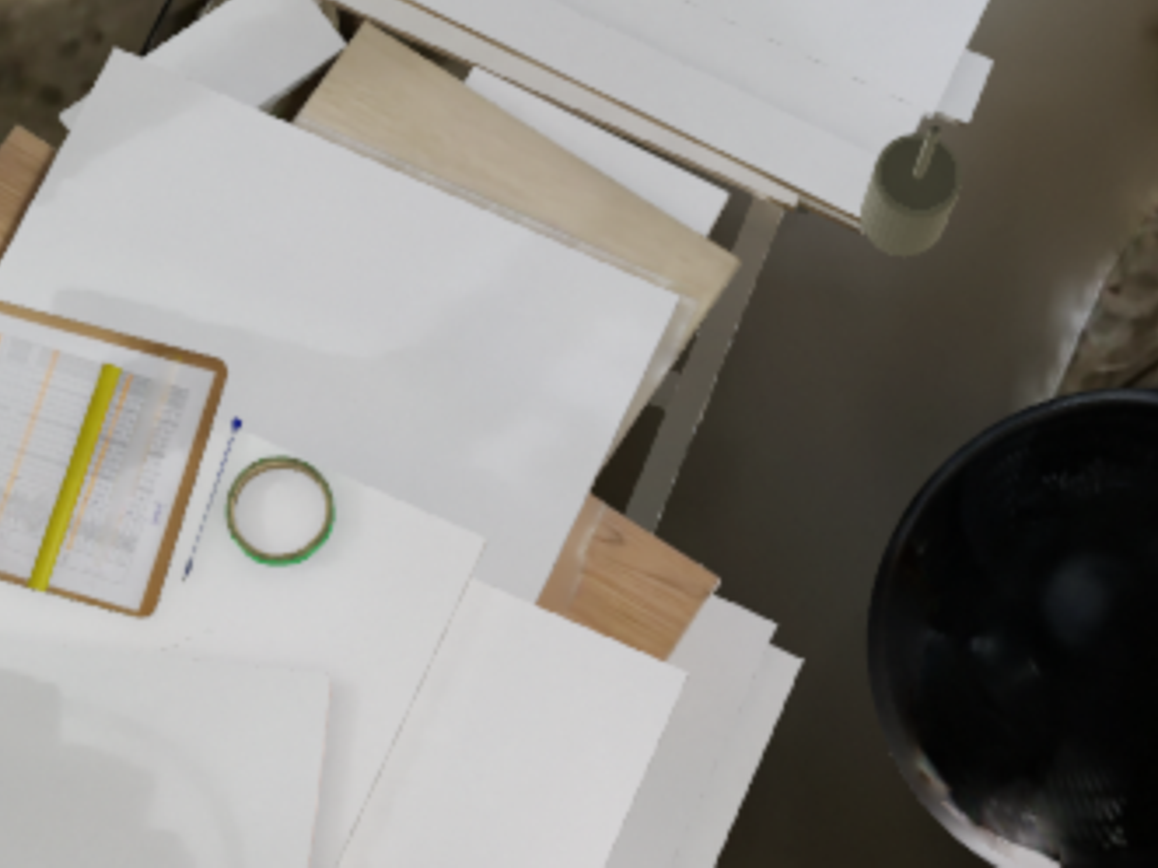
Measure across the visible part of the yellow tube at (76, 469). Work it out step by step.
Real size ≈ 20.1 cm
Edge pixels: (35, 591), (113, 364)
Size in the image = √((113 - 35)² + (591 - 364)²) = 240 px
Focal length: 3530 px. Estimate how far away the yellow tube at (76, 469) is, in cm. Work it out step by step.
Distance from the camera = focal length × real size / size in the image = 3530 × 20.1 / 240 = 295.6 cm
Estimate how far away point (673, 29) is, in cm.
332.4
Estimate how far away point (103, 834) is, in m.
2.83
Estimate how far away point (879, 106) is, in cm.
329.5
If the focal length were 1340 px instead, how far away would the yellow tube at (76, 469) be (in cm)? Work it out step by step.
Distance from the camera = focal length × real size / size in the image = 1340 × 20.1 / 240 = 112.2 cm
